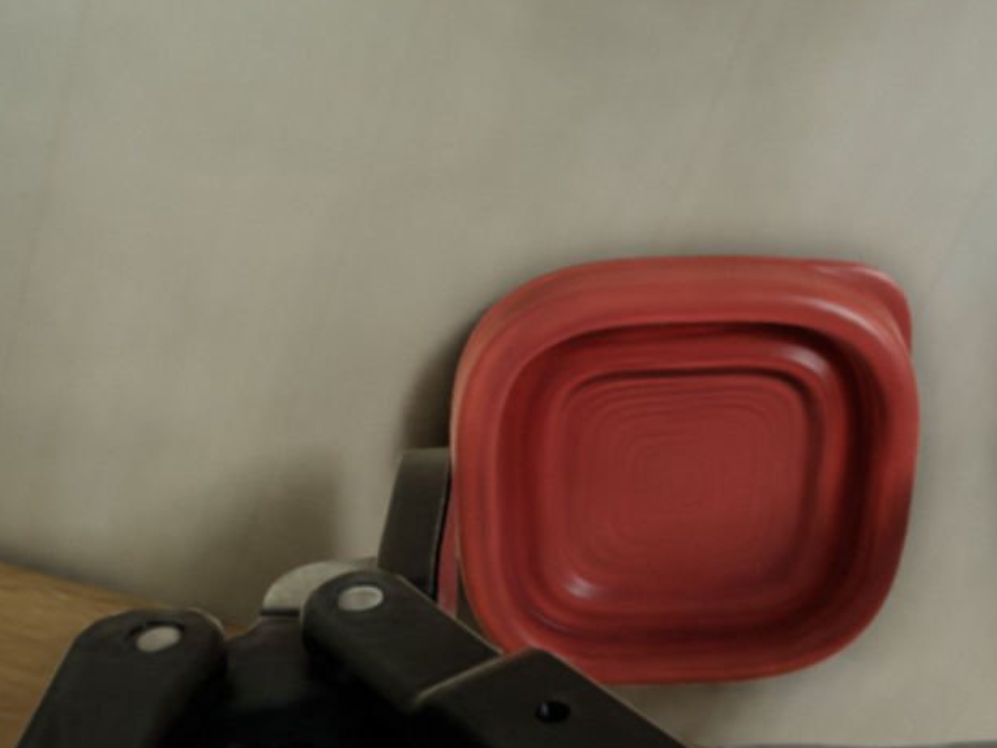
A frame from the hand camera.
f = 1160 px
the spot at (x=948, y=193) ahead of fingertips along the gripper's pointing direction - 0.6 cm.
forward gap from the fingertips along the approach axis to the spot at (x=156, y=430) - 0.7 cm.
the spot at (x=402, y=281) forward offset from the fingertips along the approach axis - 0.6 cm.
Tool tip up/down in camera frame to the spot at (x=402, y=281) - Up.
